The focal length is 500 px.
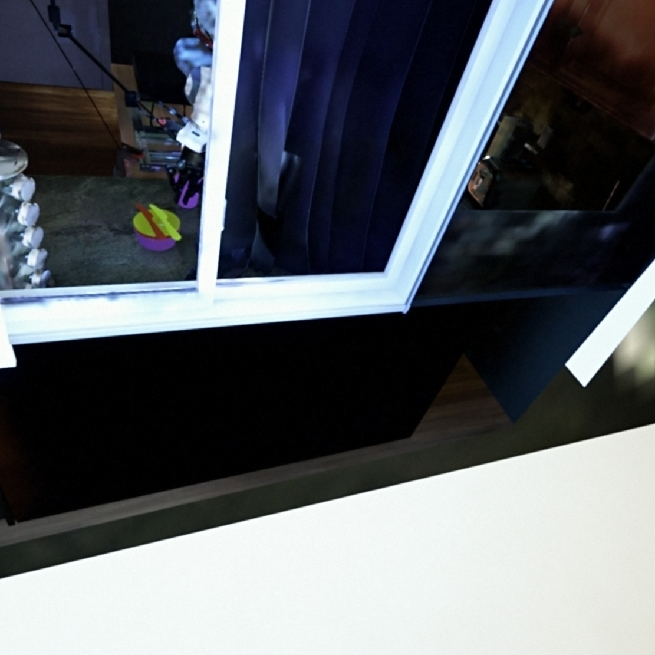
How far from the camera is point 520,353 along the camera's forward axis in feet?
7.764

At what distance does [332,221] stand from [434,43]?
1.494ft

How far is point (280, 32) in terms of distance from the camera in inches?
34.40

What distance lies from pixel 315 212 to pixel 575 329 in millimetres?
1380

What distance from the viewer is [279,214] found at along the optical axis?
1.207 metres

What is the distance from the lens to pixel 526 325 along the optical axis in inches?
91.35

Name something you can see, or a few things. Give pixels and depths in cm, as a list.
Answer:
- toaster [490,174]: 187.2 cm

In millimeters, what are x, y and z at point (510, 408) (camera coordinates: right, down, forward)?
(896, 395, 2464)

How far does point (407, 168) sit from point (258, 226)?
0.384 m

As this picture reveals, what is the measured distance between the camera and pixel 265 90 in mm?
950

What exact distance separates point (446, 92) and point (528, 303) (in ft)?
4.691

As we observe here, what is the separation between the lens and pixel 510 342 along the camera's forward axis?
7.942 ft

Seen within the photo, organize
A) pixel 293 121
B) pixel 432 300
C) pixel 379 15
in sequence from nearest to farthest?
pixel 379 15
pixel 293 121
pixel 432 300

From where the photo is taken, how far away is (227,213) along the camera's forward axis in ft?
3.997

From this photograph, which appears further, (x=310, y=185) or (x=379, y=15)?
(x=310, y=185)

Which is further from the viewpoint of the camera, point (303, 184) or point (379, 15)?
point (303, 184)

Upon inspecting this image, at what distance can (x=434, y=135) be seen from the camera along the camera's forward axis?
1162 mm

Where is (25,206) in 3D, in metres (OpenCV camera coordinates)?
(-0.584, -0.234, 0.954)
